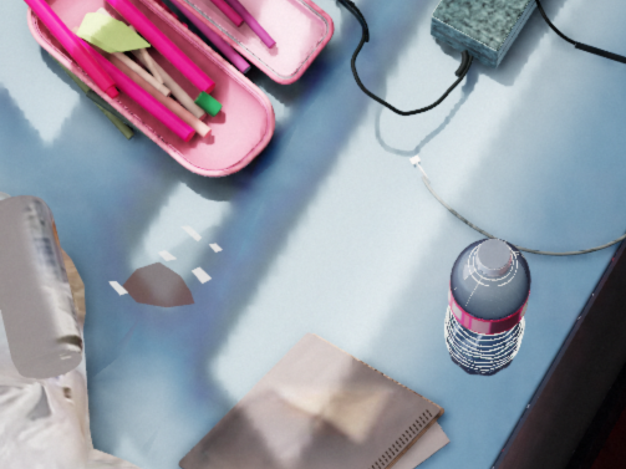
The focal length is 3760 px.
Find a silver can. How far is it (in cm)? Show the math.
Pixel: (42, 275)
Edge pixels: (11, 196), (53, 376)
Size in the image = sqrt((53 - 11)**2 + (376 - 196)**2) = 185 px
Real size ~ 15.2 cm
Distance = focal length * real size / size in the image = 3760 * 15.2 / 185 = 308.9 cm
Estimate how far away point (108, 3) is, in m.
3.24
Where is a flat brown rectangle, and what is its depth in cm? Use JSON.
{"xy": [310, 403], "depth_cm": 313.1}
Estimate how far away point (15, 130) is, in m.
3.21
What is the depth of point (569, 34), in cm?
326.9
